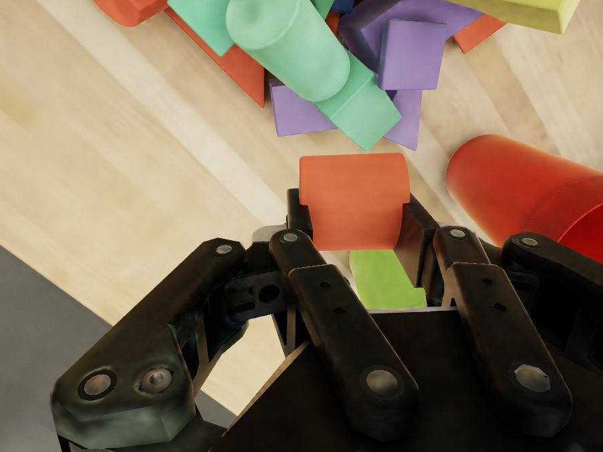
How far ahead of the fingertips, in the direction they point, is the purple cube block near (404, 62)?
approximately 0.088 m
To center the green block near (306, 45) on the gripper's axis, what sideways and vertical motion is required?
left 0.011 m, then up 0.057 m
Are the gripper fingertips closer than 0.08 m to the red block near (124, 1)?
no
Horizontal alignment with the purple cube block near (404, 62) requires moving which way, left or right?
right
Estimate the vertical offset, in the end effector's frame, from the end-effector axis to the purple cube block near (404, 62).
up 0.046 m
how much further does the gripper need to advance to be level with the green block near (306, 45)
approximately 0.056 m
